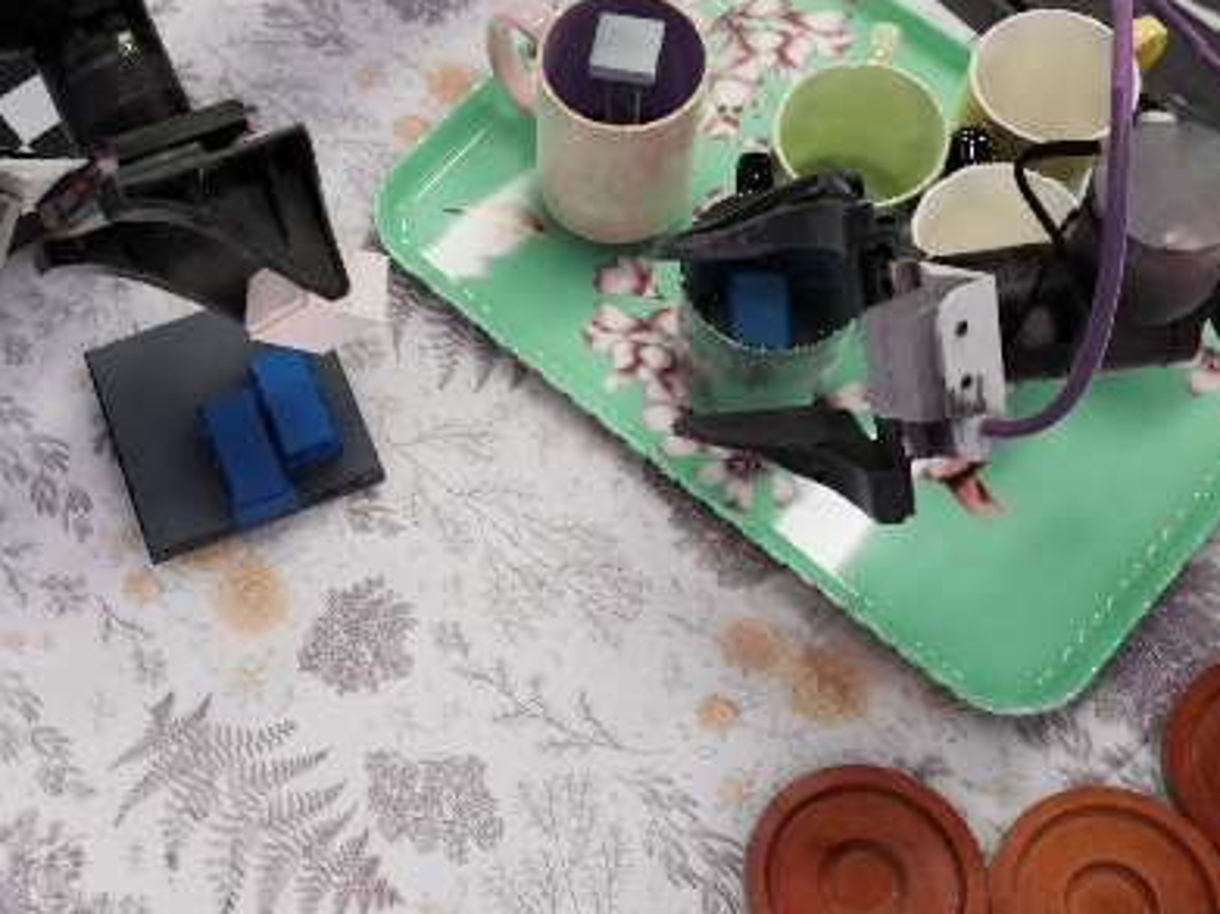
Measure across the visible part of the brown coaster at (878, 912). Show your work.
Actual size ≈ 11.1 cm
Edge pixels: (742, 885), (989, 885)
Size in pixels = 989 − 742 = 247 px
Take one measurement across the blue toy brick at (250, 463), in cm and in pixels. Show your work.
Actual size ≈ 6.6 cm
Edge pixels: (225, 396), (269, 514)
Size in pixels = √((269 − 225)² + (514 − 396)²) = 126 px
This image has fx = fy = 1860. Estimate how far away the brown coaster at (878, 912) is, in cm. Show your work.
Depth = focal length × actual size / size in pixels = 1860 × 11.1 / 247 = 83.6 cm
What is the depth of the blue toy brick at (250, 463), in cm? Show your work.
Depth = focal length × actual size / size in pixels = 1860 × 6.6 / 126 = 97.4 cm
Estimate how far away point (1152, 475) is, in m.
0.936
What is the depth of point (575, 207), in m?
0.987
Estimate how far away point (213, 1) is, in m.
1.112
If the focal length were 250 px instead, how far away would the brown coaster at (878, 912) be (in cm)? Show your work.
Depth = focal length × actual size / size in pixels = 250 × 11.1 / 247 = 11.2 cm
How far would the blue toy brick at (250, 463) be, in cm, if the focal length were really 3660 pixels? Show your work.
Depth = focal length × actual size / size in pixels = 3660 × 6.6 / 126 = 191.7 cm
